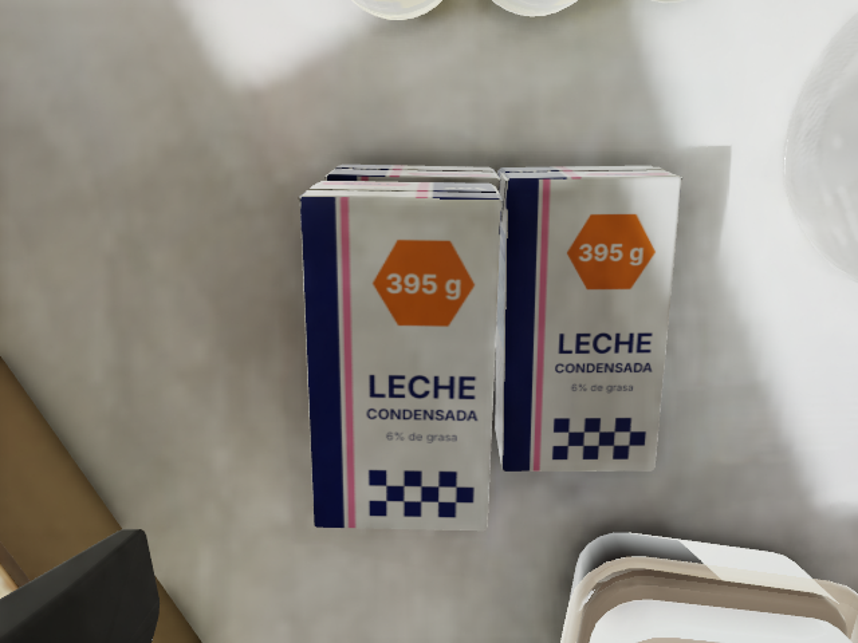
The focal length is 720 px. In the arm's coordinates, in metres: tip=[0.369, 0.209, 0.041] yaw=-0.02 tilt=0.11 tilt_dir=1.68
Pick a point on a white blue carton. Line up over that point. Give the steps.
White blue carton: at (402, 470)
Where the gripper would land: (476, 290)
Gap right in the image ~ -0.024 m
Gap up in the image ~ -0.064 m
Image right, in the arm's axes = (cos(yaw), sin(yaw)) = (cos(-0.02), sin(-0.02)) = (1.000, -0.020)
Image up, in the arm's axes = (-sin(yaw), cos(yaw)) = (0.020, 1.000)
Move = gap right * image right + gap up * image up = -0.024 * (1.000, -0.020) + (-0.064) * (0.020, 1.000) = (-0.025, -0.064) m
Goal = tip + move = (0.369, 0.209) + (-0.025, -0.064) = (0.344, 0.145) m
Distance to move = sqrt((-0.025)**2 + (-0.064)**2) = 0.069 m
Lined up already (within 0.02 m)? 0.069 >= 0.02, so no
